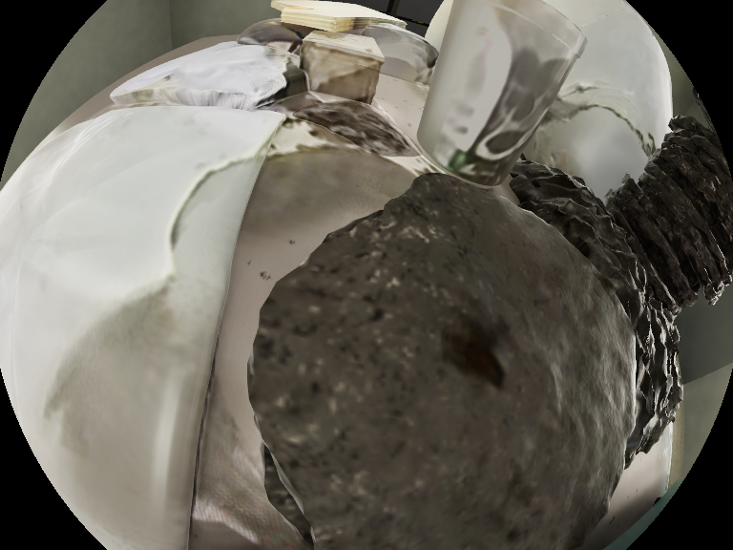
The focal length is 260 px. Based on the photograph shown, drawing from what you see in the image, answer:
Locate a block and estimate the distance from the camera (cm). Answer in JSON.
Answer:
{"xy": [341, 53], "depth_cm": 22.9}

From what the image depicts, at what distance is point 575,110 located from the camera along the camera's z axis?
0.713ft

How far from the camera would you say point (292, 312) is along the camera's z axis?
0.220 ft

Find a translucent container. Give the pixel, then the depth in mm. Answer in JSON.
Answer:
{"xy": [503, 95], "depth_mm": 150}

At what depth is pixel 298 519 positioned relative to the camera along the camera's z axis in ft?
0.16

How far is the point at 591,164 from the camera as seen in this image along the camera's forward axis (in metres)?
0.24

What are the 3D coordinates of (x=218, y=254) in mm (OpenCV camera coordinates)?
(-85, -12, 133)

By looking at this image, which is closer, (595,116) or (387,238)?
(387,238)

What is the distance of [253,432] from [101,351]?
9.1 cm

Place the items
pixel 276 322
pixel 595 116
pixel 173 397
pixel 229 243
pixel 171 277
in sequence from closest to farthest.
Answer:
pixel 276 322 < pixel 173 397 < pixel 171 277 < pixel 229 243 < pixel 595 116

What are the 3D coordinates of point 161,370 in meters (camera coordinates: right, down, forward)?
(-0.096, 0.045, 0.090)

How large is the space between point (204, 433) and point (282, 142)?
232 millimetres

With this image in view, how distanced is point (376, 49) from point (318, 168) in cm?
20.8

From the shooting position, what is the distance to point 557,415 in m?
0.07

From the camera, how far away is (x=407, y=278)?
8.2 cm

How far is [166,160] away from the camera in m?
0.15

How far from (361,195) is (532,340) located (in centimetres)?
15.7

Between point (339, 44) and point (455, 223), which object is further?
point (339, 44)

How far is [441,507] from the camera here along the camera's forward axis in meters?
0.05
